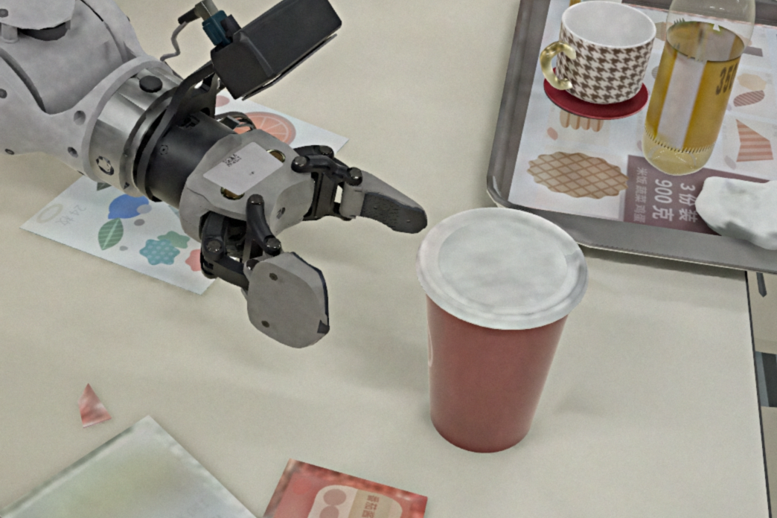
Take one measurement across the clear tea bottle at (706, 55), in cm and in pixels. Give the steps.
Physical span ≈ 5.6 cm
Edges: (664, 42), (738, 66)
Span in the image = √((738 - 664)² + (66 - 42)²) = 78 px
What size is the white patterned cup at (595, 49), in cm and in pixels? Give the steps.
Physical span ≈ 7.7 cm
Edges: (559, 38), (647, 65)
Span in the image = √((647 - 559)² + (65 - 38)²) = 92 px
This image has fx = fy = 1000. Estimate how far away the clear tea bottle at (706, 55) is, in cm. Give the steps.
Depth = focal length · physical span / span in the image = 1000 · 5.6 / 78 = 71.8 cm
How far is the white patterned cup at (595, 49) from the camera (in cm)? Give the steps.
Depth = focal length · physical span / span in the image = 1000 · 7.7 / 92 = 83.7 cm
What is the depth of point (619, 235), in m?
0.71
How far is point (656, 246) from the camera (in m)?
0.70
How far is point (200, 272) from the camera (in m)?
0.67
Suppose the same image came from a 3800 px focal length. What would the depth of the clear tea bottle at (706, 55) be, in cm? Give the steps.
Depth = focal length · physical span / span in the image = 3800 · 5.6 / 78 = 272.8 cm
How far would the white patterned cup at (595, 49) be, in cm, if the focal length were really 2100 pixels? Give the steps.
Depth = focal length · physical span / span in the image = 2100 · 7.7 / 92 = 175.8 cm
